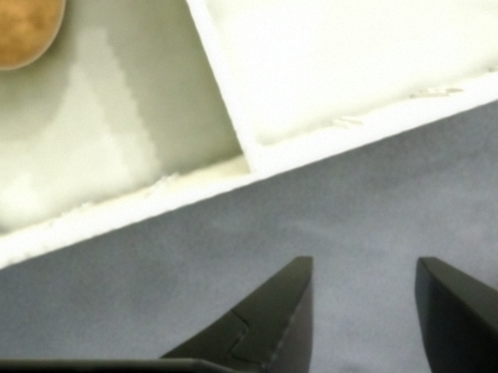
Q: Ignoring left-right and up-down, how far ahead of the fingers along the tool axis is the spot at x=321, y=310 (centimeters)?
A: The spot at x=321, y=310: 8.4 cm.
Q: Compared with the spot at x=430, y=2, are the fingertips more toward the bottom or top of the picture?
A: The fingertips are nearer the bottom of the picture than the spot at x=430, y=2.
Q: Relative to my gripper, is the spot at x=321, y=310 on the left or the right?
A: Pretty sure it's left.
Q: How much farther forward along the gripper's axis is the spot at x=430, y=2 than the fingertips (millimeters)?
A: It's 109 mm.
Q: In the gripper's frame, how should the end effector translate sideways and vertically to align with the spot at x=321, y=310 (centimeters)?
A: The gripper should go 1.0 cm left and 6.4 cm down.
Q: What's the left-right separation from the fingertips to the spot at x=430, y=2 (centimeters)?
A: My estimate is 3.3 cm right.
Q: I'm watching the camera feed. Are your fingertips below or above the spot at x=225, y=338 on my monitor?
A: In the image, the fingertips are above the spot at x=225, y=338.
